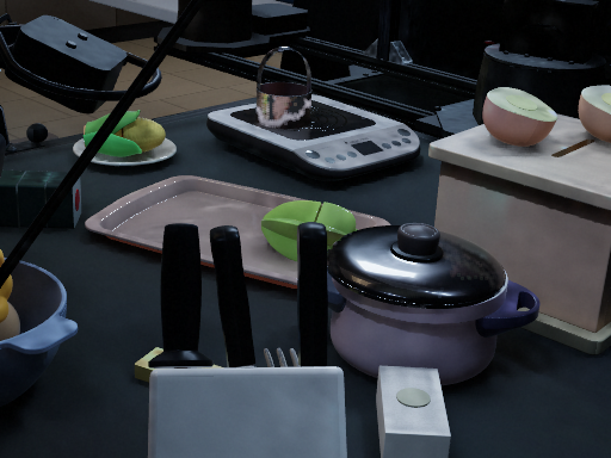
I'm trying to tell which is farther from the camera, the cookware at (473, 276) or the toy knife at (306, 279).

Farther: the cookware

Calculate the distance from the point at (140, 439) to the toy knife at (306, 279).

Around 219 mm.

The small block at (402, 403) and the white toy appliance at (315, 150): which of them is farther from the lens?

The white toy appliance is more distant.

